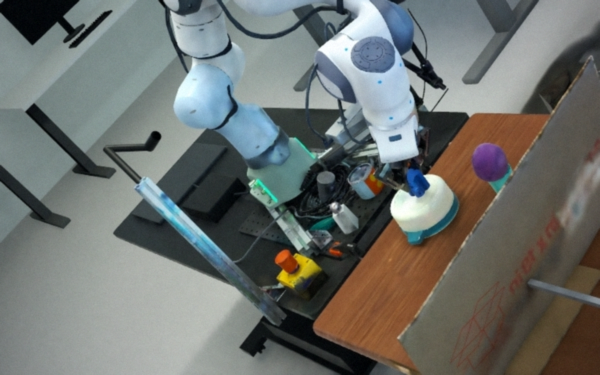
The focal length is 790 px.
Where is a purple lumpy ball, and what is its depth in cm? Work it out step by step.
Position in the image: (492, 169)
Opposite edges: (483, 143), (495, 181)
Apparent span = sqrt((495 - 483)^2 + (181 - 143)^2) = 40 px
Actual span ≈ 6.9 cm
Distance = focal length * actual span / apparent span = 790 * 6.9 / 40 = 136.3 cm
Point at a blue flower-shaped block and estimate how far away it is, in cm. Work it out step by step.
Position in the image: (419, 189)
Opposite edges: (418, 169), (418, 197)
Apparent span = 197 - 169 = 28 px
Actual span ≈ 5.3 cm
Distance = focal length * actual span / apparent span = 790 * 5.3 / 28 = 149.5 cm
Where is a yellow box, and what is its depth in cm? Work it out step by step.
Position in the image: (298, 275)
Opposite edges: (275, 257), (318, 289)
Apparent span = sqrt((318 - 275)^2 + (289 - 257)^2) = 54 px
Actual span ≈ 11.5 cm
Distance = focal length * actual span / apparent span = 790 * 11.5 / 54 = 168.2 cm
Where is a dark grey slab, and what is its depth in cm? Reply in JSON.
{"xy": [205, 162], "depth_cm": 253.1}
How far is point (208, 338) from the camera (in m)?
3.176
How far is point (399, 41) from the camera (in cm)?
131.7
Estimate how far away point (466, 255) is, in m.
1.194
